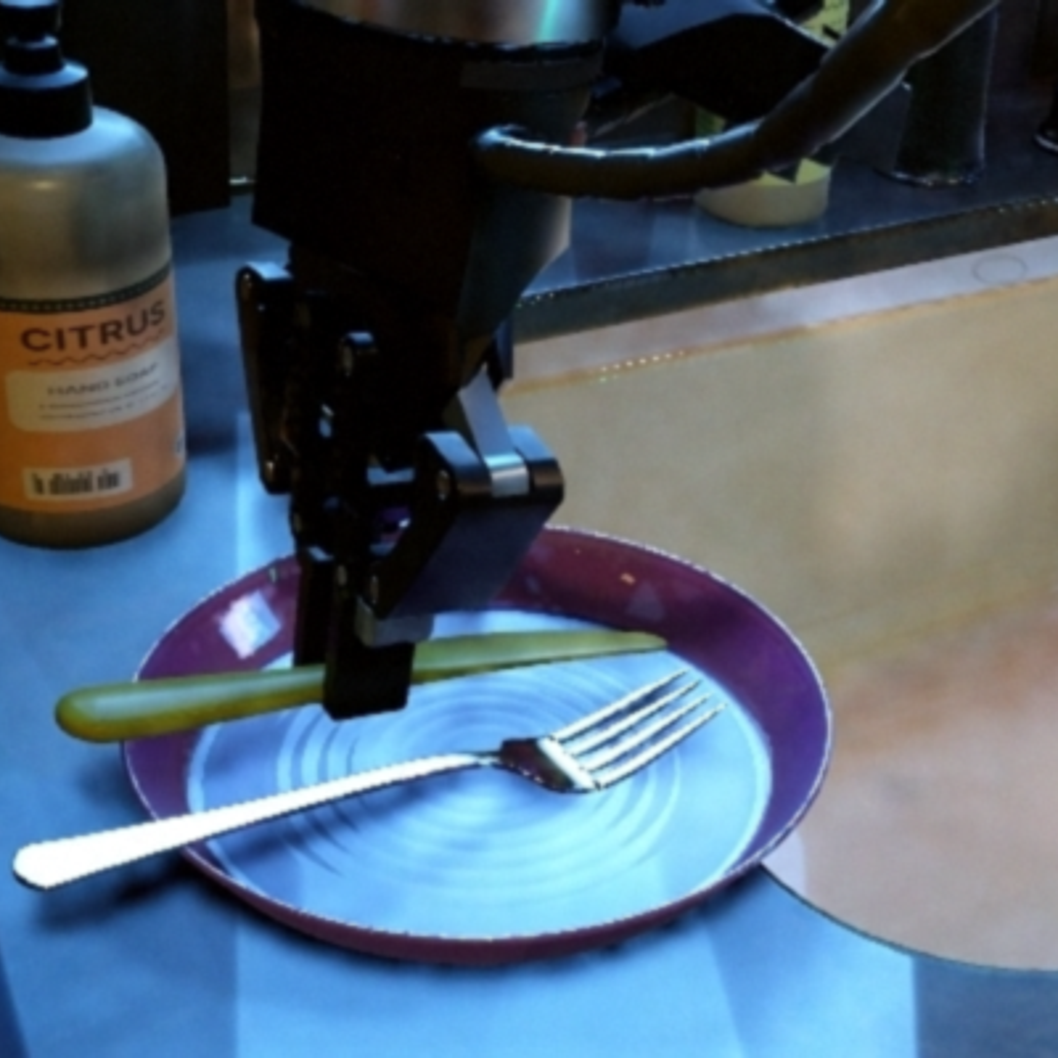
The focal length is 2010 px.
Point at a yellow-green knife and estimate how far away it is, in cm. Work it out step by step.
Location: (231, 691)
Edges: (55, 719), (322, 689)
Span in the image = √((322 − 55)² + (719 − 689)²) = 269 px
Real span ≈ 6.5 cm
Distance from the camera = focal length × real span / span in the image = 2010 × 6.5 / 269 = 48.6 cm
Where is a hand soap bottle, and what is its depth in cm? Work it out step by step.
Location: (48, 329)
Edges: (40, 140), (72, 549)
Span in the image = √((72 − 40)² + (549 − 140)²) = 410 px
Real span ≈ 12.4 cm
Distance from the camera = focal length × real span / span in the image = 2010 × 12.4 / 410 = 60.8 cm
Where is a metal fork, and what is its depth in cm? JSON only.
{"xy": [83, 860], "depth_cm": 45.4}
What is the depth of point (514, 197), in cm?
44.1
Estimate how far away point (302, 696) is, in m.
0.509
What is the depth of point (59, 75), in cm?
56.3
